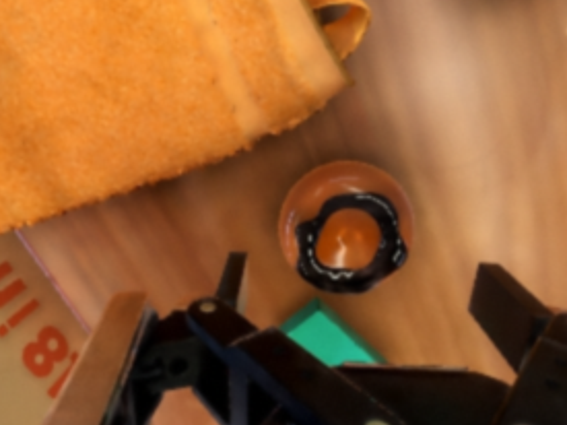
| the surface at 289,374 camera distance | 82 millimetres |
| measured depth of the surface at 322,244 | 180 millimetres |
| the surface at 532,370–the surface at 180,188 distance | 158 millimetres |
